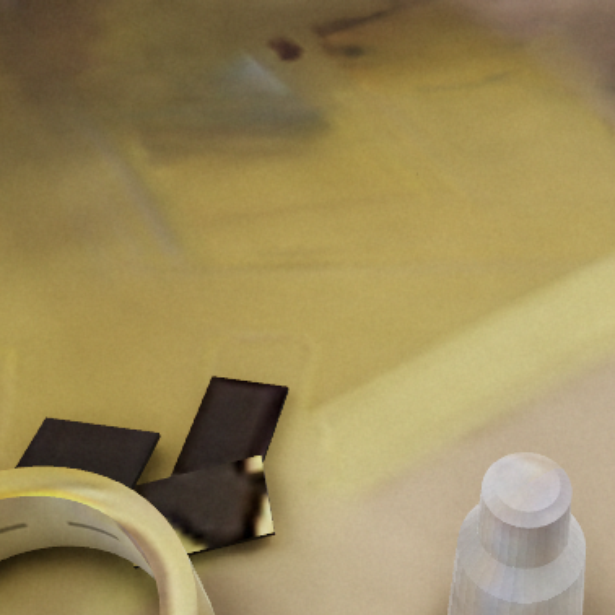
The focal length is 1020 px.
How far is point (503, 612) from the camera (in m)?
0.21
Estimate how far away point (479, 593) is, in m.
0.21
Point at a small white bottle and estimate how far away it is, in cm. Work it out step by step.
Pixel: (542, 612)
Endpoints: (451, 586), (582, 602)
Size in the image = √((582 − 451)² + (602 − 586)²) = 132 px
Real size ≈ 2.9 cm
Distance from the camera = focal length × real size ÷ size in the image = 1020 × 2.9 ÷ 132 = 22.4 cm
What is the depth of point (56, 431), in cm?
28.7
